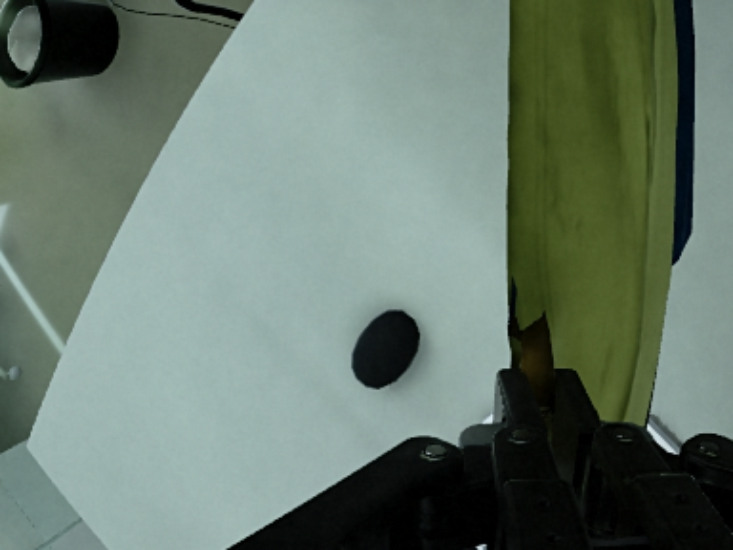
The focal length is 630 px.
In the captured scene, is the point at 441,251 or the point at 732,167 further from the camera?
the point at 441,251

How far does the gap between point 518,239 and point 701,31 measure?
1.305 feet

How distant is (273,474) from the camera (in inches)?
29.37

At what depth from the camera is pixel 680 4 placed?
0.284m

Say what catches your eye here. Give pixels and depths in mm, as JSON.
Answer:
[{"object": "mouse", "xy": [388, 358], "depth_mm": 595}]

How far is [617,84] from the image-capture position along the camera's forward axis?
0.649 feet

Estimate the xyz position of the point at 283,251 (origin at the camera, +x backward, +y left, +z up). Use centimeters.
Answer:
(-65.8, 8.7, 2.5)

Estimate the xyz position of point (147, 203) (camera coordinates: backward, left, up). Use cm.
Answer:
(-73.4, 26.5, 8.9)

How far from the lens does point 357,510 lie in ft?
0.322

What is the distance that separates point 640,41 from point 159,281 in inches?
25.93

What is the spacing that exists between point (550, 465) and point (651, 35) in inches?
7.56

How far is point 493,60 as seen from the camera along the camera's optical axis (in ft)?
1.688

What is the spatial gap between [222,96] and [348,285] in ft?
0.803

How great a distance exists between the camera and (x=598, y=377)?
8.65 inches

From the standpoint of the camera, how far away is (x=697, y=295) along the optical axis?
0.479m

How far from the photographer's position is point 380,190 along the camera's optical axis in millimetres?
591

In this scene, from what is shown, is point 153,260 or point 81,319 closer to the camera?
point 153,260

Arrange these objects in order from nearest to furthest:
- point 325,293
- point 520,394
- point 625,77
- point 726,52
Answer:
point 520,394 → point 625,77 → point 726,52 → point 325,293
